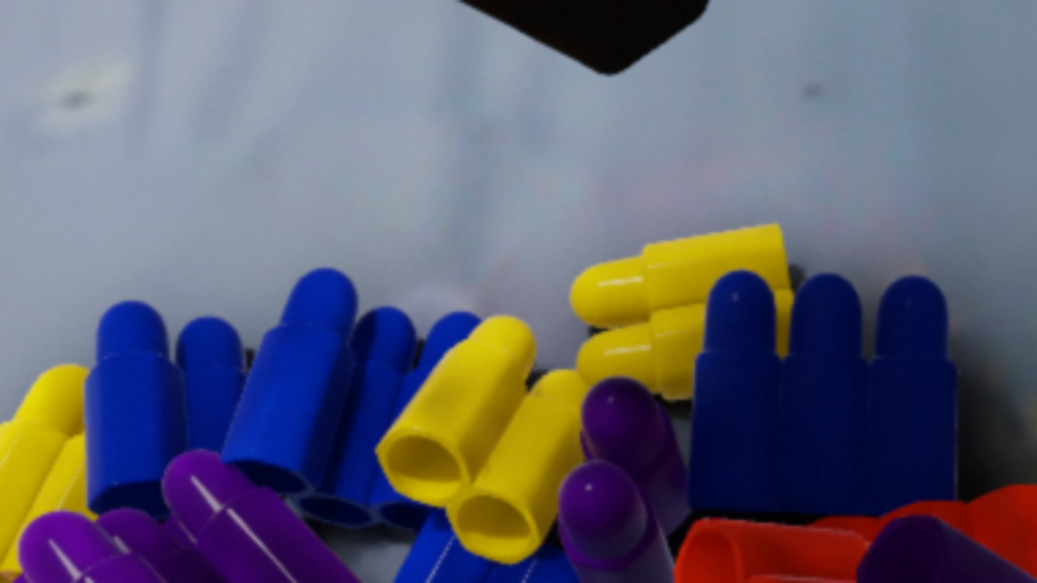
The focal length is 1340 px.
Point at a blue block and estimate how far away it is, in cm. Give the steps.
Position in the image: (863, 461)
Endpoints: (692, 388), (957, 397)
Span in pixels = sqrt((957 - 692)^2 + (397 - 388)^2) = 265 px
True span: about 4.2 cm
Distance = focal length * true span / span in pixels = 1340 * 4.2 / 265 = 21.2 cm
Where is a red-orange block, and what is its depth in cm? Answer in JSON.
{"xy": [792, 581], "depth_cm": 16.6}
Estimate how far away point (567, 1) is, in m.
0.133
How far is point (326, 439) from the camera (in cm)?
21.7
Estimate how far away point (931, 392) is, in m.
0.209
